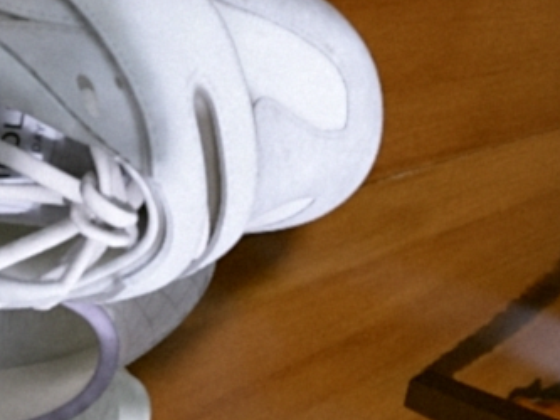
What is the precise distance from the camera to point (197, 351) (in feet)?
2.157

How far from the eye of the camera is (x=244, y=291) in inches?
26.49

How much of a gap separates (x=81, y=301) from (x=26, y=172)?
4.4 centimetres

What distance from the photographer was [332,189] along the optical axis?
38.2 centimetres

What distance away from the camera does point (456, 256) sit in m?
0.894

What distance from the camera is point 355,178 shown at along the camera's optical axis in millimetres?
390

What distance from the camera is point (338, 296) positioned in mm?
766

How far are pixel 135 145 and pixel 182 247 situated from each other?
0.033m

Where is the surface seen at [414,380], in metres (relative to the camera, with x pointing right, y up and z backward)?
(0.119, -0.151, -0.906)

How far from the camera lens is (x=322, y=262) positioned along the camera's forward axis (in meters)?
0.731

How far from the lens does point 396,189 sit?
773 millimetres

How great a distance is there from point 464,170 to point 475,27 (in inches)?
4.93

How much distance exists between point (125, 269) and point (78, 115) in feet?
0.158

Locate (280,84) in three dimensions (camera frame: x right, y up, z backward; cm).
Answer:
(0.0, 4.0, -34.4)

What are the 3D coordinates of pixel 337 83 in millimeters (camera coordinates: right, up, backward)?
(20, 44, -364)

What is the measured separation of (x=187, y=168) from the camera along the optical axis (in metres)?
0.298
